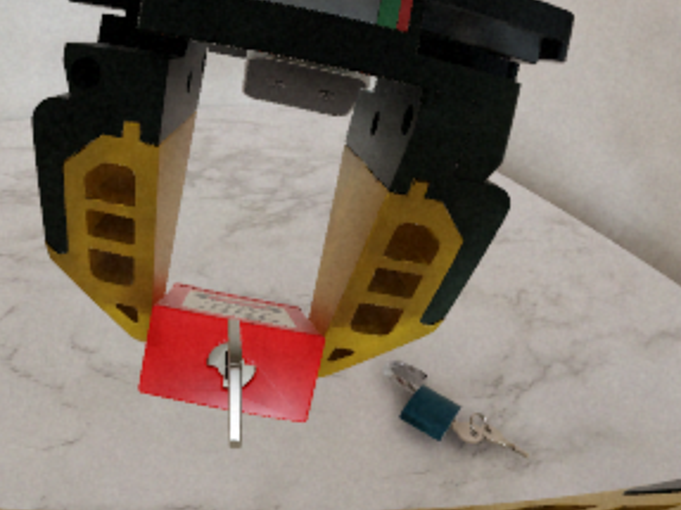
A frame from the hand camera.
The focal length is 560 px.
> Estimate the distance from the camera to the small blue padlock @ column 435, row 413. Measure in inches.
10.6 in.
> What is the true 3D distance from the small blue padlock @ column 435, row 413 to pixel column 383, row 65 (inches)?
8.4 in.
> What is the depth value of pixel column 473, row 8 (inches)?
3.6 in.
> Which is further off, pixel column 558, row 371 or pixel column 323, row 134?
Pixel column 323, row 134.
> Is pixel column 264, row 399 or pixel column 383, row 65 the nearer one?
Pixel column 383, row 65.
